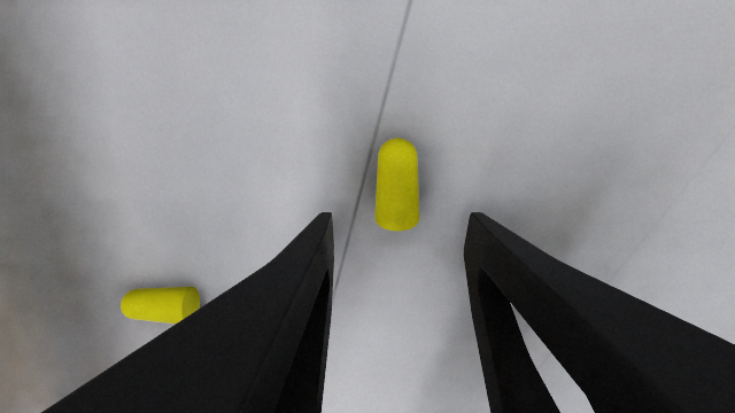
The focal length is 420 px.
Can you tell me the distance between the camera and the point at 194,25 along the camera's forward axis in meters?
0.096

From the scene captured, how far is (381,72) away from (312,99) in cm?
1.9

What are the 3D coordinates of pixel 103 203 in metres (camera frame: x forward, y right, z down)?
(0.126, -0.079, -0.001)

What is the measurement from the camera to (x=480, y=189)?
12.2 cm

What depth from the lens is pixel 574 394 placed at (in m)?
0.187

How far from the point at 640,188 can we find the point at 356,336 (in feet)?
0.357

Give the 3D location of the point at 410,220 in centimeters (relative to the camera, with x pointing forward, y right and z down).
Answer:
(11.5, 1.2, 0.4)

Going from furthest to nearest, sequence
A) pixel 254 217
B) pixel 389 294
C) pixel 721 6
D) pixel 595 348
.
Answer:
1. pixel 389 294
2. pixel 254 217
3. pixel 721 6
4. pixel 595 348

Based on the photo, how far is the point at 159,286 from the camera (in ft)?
0.483

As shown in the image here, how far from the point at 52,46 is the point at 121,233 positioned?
0.189 feet

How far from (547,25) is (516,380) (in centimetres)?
7.8

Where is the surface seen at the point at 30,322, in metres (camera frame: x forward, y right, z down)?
(0.160, -0.128, 0.044)

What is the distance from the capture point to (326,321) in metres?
0.096

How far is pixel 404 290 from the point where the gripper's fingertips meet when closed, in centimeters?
4.5

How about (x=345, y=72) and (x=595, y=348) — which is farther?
(x=345, y=72)

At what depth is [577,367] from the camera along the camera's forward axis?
5.6 centimetres

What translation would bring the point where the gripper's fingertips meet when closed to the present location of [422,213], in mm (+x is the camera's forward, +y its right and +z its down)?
(18, 8, -5)

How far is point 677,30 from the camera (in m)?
0.096

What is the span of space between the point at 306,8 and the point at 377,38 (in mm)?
17

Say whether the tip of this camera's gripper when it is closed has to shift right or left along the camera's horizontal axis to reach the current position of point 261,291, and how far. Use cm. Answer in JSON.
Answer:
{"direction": "left", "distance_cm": 2.4}

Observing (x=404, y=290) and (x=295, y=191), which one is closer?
(x=295, y=191)

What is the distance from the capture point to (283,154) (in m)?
0.116

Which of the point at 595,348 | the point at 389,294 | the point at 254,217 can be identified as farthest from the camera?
the point at 389,294

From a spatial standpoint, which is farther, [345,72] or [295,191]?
[295,191]

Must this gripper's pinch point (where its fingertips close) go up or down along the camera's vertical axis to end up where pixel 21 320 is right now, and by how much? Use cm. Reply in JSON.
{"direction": "down", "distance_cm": 3.6}

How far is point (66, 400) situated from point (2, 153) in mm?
110

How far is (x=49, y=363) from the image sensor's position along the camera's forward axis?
175mm
